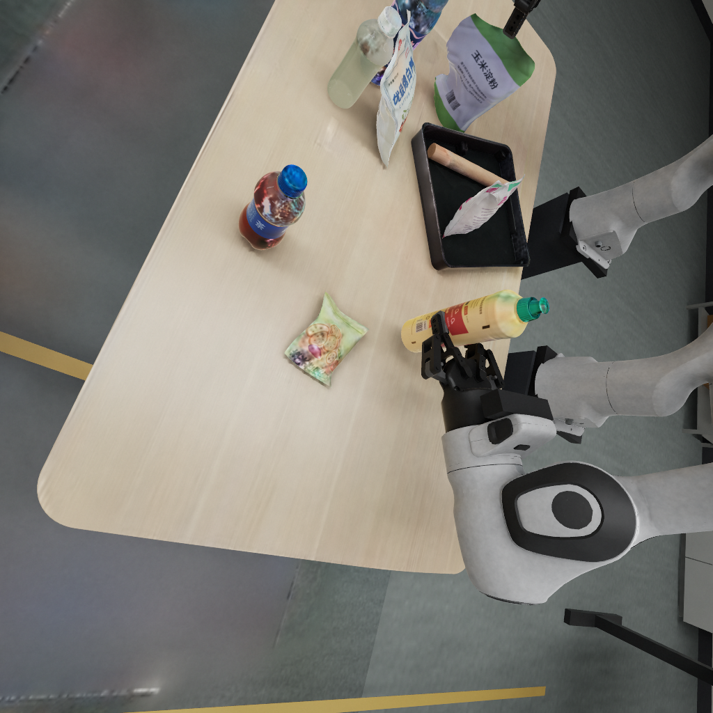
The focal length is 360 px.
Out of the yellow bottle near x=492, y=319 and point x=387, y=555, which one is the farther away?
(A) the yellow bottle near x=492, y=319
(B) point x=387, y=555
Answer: B
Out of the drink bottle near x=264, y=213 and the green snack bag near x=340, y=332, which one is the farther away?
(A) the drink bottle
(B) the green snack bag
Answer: B
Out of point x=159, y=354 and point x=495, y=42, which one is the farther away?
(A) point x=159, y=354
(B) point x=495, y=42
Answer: B
